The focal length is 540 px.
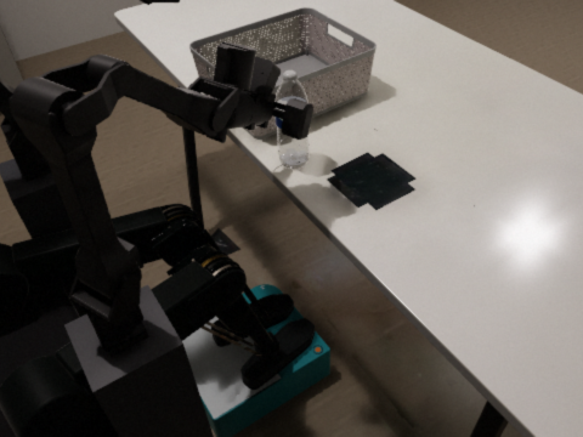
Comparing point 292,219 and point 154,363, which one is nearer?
point 154,363

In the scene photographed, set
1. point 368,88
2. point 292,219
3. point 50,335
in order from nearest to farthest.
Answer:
point 50,335, point 368,88, point 292,219

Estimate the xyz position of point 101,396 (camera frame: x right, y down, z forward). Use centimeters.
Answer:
(-27.5, 25.7, 79.0)

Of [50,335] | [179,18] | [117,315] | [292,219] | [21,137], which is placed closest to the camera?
[117,315]

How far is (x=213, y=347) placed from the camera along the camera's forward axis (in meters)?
1.602

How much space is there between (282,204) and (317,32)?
952 mm

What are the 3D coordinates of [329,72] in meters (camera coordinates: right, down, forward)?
(0.084, -0.320, 1.180)

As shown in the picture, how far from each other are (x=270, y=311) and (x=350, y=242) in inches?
29.09

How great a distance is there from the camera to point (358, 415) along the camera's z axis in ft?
5.163

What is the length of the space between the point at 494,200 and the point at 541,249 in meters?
0.136

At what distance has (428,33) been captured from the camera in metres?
1.534

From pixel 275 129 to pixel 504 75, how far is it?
61.6 centimetres

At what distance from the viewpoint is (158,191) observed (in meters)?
2.341

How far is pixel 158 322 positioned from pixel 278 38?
0.846 metres

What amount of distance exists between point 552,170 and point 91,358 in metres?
0.917

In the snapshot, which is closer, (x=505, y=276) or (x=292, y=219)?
(x=505, y=276)

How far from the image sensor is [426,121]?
3.995 ft

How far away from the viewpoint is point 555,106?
4.077 ft

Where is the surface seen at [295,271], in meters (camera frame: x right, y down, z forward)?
(0.016, 0.194, 1.982)

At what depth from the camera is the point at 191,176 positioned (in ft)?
6.191

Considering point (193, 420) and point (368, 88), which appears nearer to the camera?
point (193, 420)

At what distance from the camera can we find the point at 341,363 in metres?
1.700

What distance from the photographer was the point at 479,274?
2.929ft
